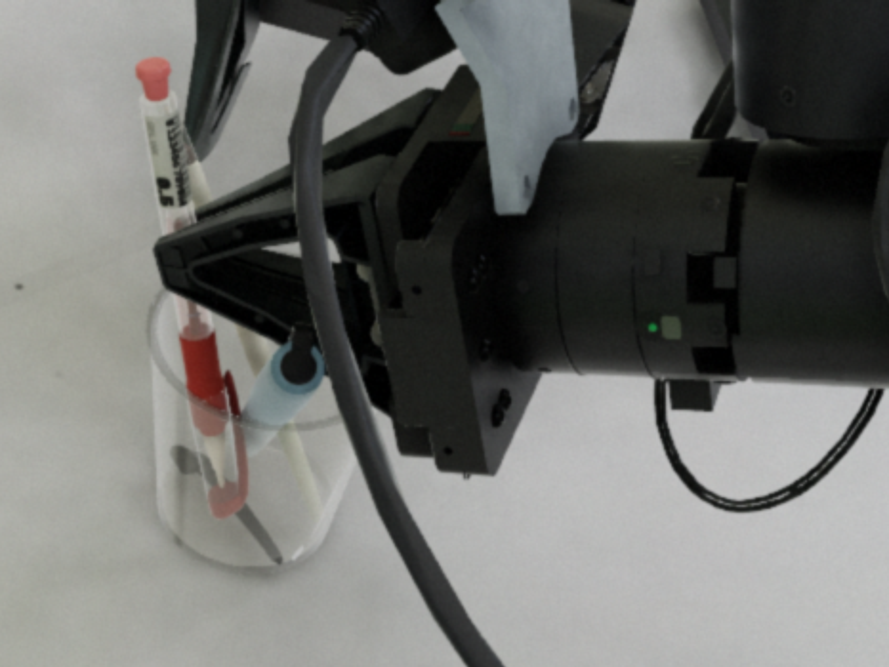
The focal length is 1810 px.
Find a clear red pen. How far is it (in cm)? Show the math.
Location: (153, 105)
Endpoints: (151, 57), (179, 230)
Apparent size = √((179 - 151)² + (230 - 57)²) = 175 px
Real size ≈ 4.7 cm
Distance = focal length · real size / apparent size = 1810 · 4.7 / 175 = 48.6 cm
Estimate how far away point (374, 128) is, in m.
0.457
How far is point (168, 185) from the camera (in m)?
0.471
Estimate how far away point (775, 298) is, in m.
0.398
